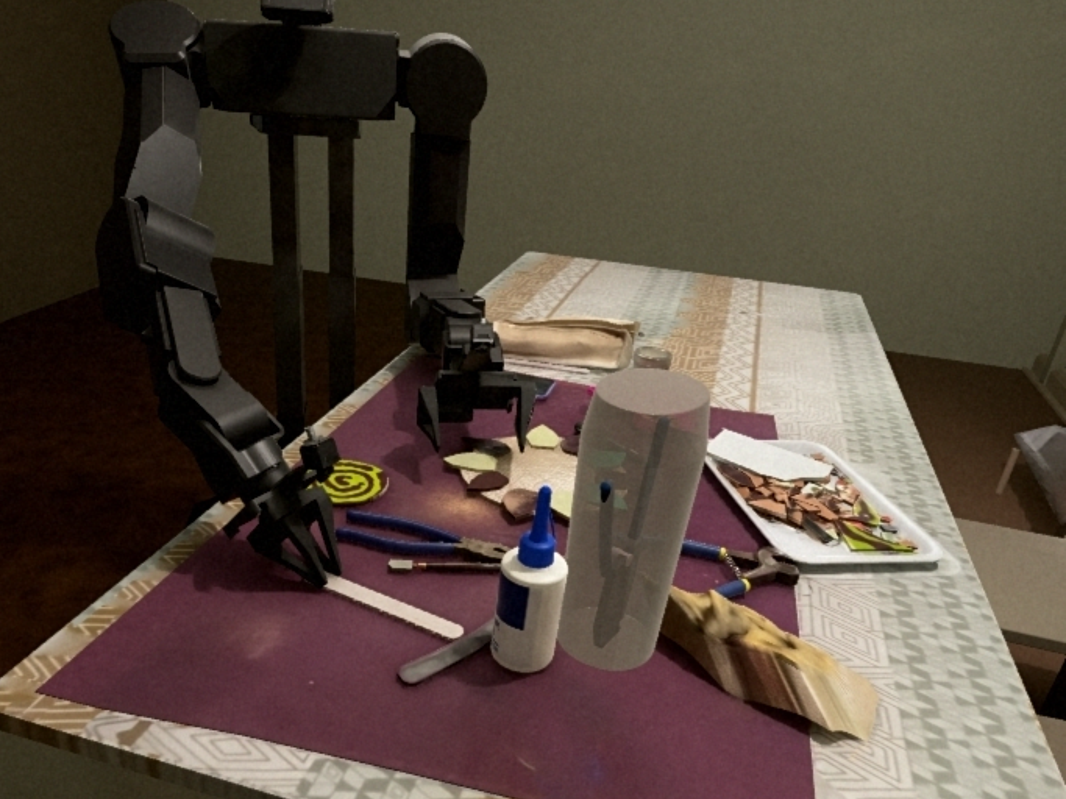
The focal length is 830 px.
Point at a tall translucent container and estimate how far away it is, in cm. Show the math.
Position in the image: (609, 621)
Edges: (605, 669), (656, 368)
Apparent size = sqrt((656 - 605)^2 + (669 - 368)^2) = 305 px
Physical size ≈ 26.4 cm
Depth = focal length * physical size / apparent size = 830 * 26.4 / 305 = 71.8 cm
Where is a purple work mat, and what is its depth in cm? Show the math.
Position in the image: (283, 631)
Edges: (135, 603), (811, 756)
Apparent size = sqrt((811 - 135)^2 + (756 - 603)^2) = 693 px
Physical size ≈ 60.1 cm
Depth = focal length * physical size / apparent size = 830 * 60.1 / 693 = 72.0 cm
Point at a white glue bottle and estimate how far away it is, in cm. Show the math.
Position in the image: (520, 651)
Edges: (494, 607), (560, 615)
Apparent size = sqrt((560 - 494)^2 + (615 - 607)^2) = 66 px
Physical size ≈ 5.6 cm
Depth = focal length * physical size / apparent size = 830 * 5.6 / 66 = 70.4 cm
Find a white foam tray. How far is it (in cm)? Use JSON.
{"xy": [929, 550], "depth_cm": 92.9}
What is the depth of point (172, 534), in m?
2.218
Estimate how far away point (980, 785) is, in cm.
64.0
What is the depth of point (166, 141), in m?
1.040
